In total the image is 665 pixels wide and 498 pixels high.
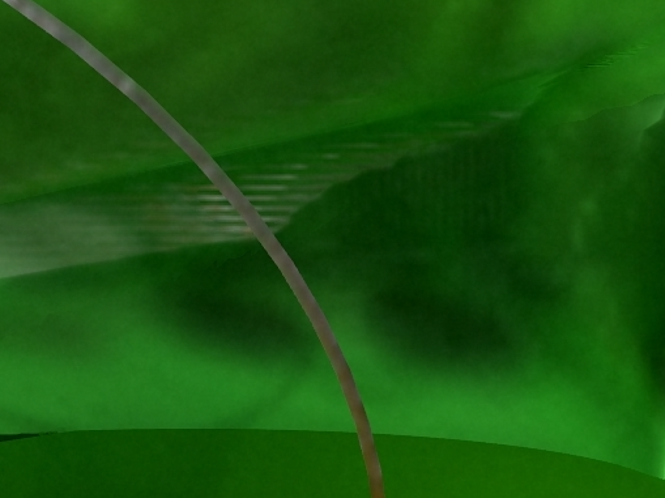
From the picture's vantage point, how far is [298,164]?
0.626 ft

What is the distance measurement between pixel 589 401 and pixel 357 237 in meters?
0.07

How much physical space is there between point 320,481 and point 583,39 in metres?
0.13

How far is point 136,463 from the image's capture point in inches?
9.18

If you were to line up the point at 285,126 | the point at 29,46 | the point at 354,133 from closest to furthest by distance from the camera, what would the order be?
the point at 29,46 → the point at 285,126 → the point at 354,133

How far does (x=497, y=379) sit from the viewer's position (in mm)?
208

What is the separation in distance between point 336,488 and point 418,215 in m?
0.07

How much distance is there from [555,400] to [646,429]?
2.2cm

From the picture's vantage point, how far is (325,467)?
0.22 m

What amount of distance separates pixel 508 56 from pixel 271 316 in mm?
111

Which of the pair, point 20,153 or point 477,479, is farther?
point 477,479

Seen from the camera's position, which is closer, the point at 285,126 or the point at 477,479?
the point at 285,126

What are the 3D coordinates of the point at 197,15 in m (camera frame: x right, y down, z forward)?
(-0.018, -0.031, 0.111)

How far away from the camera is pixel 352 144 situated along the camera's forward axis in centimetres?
18.6

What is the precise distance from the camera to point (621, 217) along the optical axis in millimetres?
188

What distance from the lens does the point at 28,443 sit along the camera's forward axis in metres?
0.25

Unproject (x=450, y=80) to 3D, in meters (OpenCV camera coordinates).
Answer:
(0.019, -0.027, 0.132)

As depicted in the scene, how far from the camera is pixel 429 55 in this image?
4.87 inches

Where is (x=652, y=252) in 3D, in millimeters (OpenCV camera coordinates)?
(72, 1, 186)

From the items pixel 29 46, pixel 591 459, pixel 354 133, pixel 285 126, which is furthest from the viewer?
pixel 591 459

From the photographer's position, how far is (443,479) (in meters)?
0.20

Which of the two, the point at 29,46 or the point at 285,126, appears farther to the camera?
the point at 285,126

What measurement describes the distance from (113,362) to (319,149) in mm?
94
